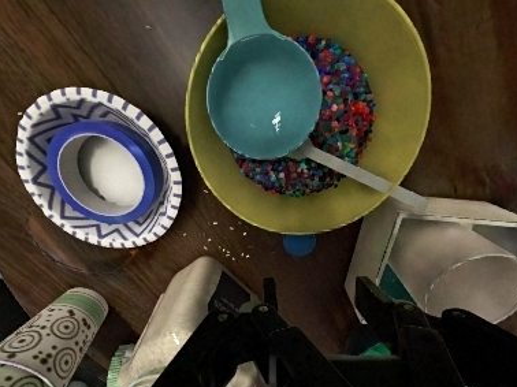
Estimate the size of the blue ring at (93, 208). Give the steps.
Real span ~ 10.1 cm
Edge pixels: (69, 205), (140, 134)
Span in pixels = sqrt((140 - 69)**2 + (205 - 134)**2) = 100 px
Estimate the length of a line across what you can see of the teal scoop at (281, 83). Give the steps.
Real span ~ 7.7 cm
Edge pixels: (210, 71), (321, 90)
Span in pixels = sqrt((321 - 210)**2 + (90 - 71)**2) = 113 px
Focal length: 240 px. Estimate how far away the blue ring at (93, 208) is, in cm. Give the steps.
Depth = focal length * real span / span in pixels = 240 * 10.1 / 100 = 24.2 cm
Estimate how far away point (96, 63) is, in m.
0.220
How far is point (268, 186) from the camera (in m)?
0.242
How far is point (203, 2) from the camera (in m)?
0.202
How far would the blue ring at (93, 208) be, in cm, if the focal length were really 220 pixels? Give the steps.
Depth = focal length * real span / span in pixels = 220 * 10.1 / 100 = 22.2 cm
